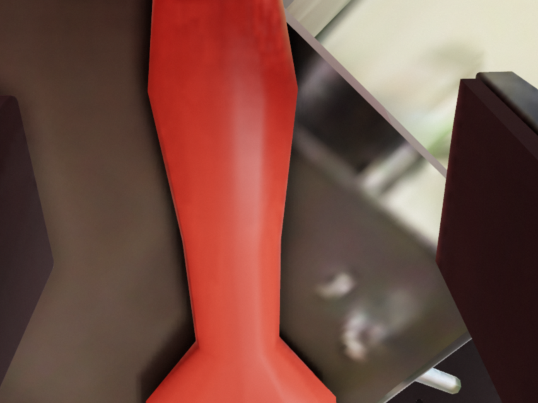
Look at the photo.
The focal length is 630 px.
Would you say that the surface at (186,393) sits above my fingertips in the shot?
no
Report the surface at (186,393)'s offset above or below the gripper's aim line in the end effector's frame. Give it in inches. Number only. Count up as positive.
-1.8
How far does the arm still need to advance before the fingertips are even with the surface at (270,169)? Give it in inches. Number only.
0.4
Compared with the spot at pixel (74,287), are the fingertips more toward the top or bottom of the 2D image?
top
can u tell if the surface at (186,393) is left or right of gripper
left
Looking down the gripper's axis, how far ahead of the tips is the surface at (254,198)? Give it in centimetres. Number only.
1.0
